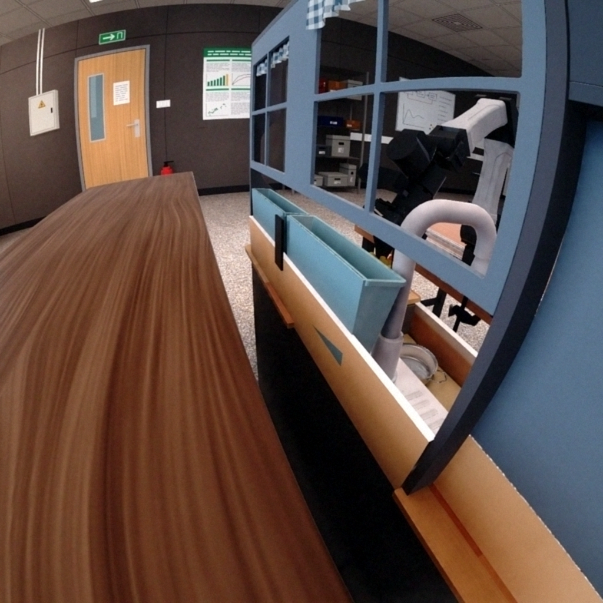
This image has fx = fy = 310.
(1) How far does the spot at pixel (29, 231) lie from the point of view of this shot?
Solution: 53.0cm
(2) How far does the spot at pixel (192, 433) lie from the point of view of this shot?
Solution: 16.3cm
(3) How far does the spot at pixel (255, 207) lie from the point of view of this shot?
Solution: 68.6cm
(4) How far does the spot at pixel (539, 460) lie from the point of view of this shot?
Solution: 14.9cm
(5) How far does the spot at pixel (159, 216) lie from the point of view of this shot?
Solution: 55.1cm
(6) How far does the spot at pixel (423, 374) lie from the point of view of this shot?
Solution: 54.5cm
(7) distance camera the spot at pixel (597, 334)
Solution: 11.3cm
